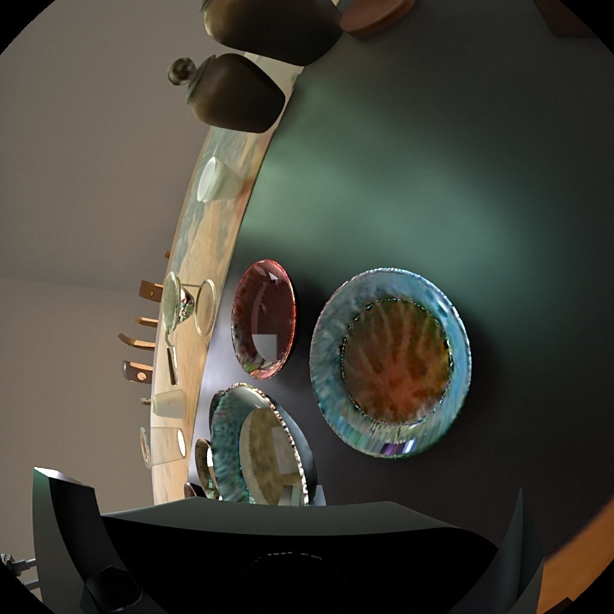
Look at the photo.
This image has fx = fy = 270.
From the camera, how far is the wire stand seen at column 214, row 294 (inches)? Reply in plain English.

It's 12.5 in away.

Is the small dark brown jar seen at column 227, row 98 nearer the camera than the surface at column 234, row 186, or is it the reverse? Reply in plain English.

The small dark brown jar seen at column 227, row 98 is the nearer one.

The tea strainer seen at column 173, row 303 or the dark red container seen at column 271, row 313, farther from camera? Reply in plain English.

The tea strainer sits farther back.

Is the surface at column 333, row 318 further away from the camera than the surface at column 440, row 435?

yes

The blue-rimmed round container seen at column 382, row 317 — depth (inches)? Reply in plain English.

Approximately 5.0 in.

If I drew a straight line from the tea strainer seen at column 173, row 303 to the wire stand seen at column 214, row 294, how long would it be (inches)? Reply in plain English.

It's about 2.7 in.

